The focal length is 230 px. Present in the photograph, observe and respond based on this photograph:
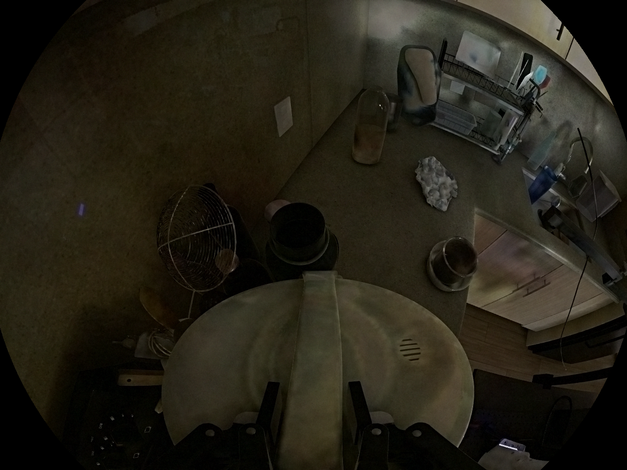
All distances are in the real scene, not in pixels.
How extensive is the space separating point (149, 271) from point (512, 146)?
4.703 ft

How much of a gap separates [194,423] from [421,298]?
20.58 inches

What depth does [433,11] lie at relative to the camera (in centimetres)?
51.7

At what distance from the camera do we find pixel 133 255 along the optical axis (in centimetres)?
26.6

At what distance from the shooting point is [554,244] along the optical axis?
0.533 metres

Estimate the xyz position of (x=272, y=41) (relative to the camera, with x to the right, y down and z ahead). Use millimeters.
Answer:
(-84, -397, 336)

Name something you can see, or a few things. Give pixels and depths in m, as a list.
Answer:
- blue cup (542, 177): 0.592 m
- white chopping board (486, 57): 0.527 m
- wire sieve (157, 235): 0.247 m
- dish rack (452, 69): 0.665 m

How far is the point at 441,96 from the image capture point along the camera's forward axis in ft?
2.812

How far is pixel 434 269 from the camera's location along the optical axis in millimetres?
498

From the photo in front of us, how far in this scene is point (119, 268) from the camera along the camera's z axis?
24.5 centimetres

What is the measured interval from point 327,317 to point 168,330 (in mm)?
282

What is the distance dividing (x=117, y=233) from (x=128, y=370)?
18.7 centimetres

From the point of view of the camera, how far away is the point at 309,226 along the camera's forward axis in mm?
381

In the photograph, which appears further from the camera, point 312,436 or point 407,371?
point 407,371

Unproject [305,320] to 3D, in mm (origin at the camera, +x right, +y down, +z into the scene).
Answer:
(-5, 60, 150)

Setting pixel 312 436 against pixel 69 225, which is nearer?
pixel 312 436

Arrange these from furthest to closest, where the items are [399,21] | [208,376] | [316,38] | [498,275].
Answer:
[498,275], [399,21], [316,38], [208,376]

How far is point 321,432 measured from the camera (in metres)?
0.081
